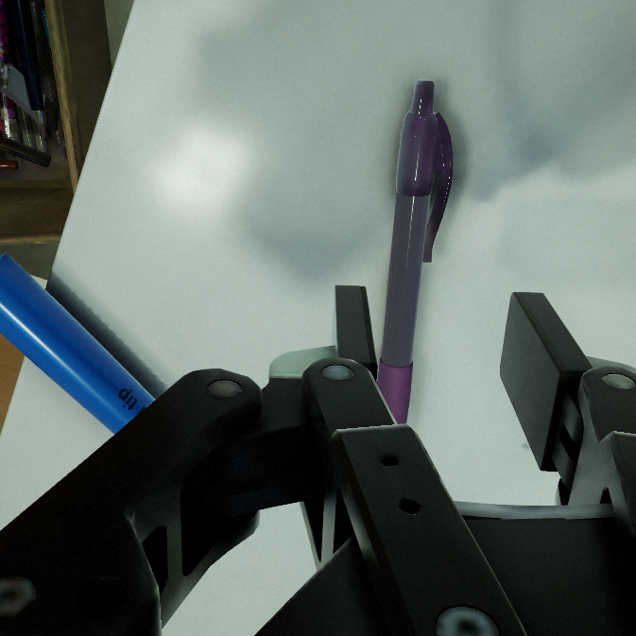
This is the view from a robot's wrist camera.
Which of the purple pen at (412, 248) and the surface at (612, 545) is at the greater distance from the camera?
the purple pen at (412, 248)

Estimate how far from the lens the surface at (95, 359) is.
24 centimeters

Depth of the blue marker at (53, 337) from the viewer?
23 centimeters

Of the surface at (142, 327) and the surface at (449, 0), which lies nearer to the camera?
the surface at (449, 0)

